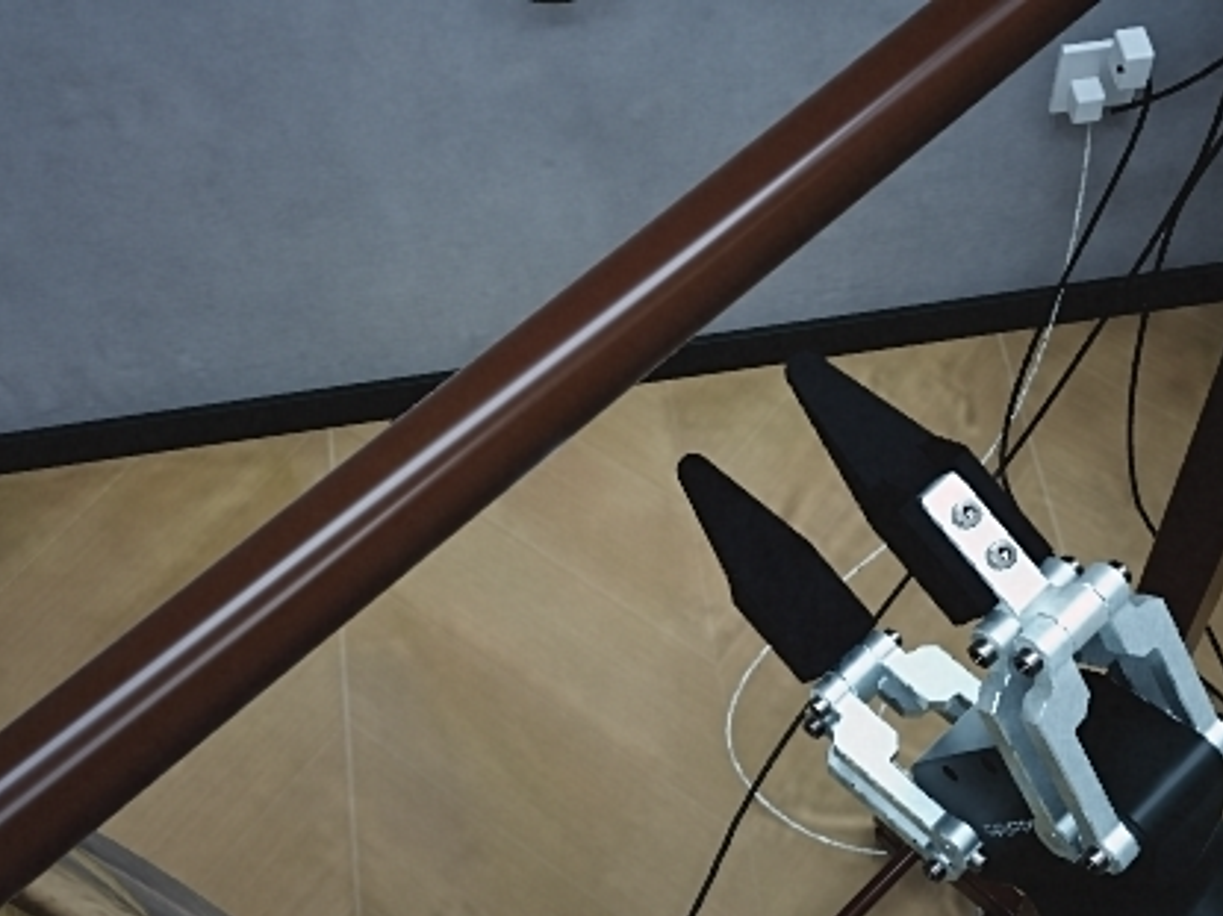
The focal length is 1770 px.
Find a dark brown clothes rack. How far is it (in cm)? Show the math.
Position in the image: (859, 142)
Endpoints: (448, 379), (525, 473)
Size in the image = √((525 - 448)² + (473 - 379)²) = 122 px
Real size ≈ 2.4 cm
Distance = focal length · real size / size in the image = 1770 · 2.4 / 122 = 34.8 cm
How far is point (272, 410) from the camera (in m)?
2.023
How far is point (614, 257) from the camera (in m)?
0.367
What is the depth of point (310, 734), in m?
1.877
